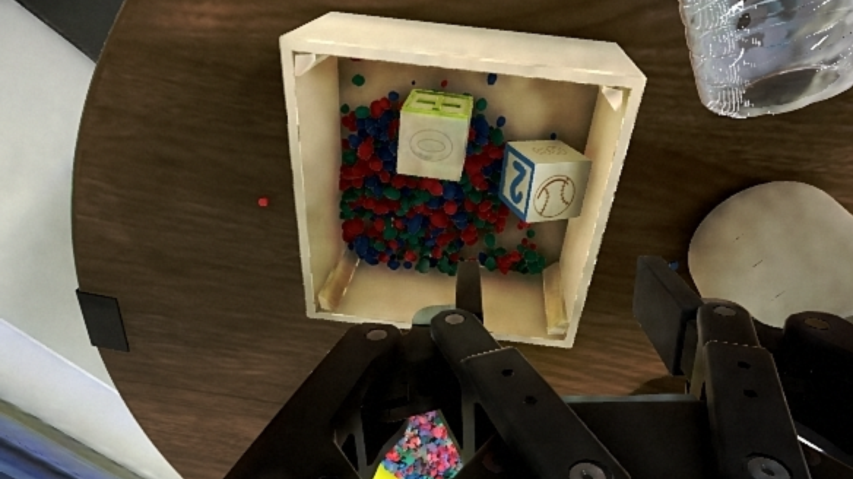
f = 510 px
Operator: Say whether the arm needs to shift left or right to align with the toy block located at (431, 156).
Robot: left
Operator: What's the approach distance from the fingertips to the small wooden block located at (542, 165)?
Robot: about 60 mm
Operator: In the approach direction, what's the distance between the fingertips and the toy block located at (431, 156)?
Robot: about 65 mm
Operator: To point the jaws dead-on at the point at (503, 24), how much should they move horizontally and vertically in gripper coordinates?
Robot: 13 mm left / 83 mm up
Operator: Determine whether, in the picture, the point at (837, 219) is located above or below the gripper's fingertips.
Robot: above
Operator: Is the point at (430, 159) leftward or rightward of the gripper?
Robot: left
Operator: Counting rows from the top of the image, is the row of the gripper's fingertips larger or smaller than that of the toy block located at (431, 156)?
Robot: larger
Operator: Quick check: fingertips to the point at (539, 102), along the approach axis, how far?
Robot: about 94 mm
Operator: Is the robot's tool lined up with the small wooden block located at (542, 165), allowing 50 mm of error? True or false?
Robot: true
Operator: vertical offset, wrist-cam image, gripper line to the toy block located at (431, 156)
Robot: 29 mm up
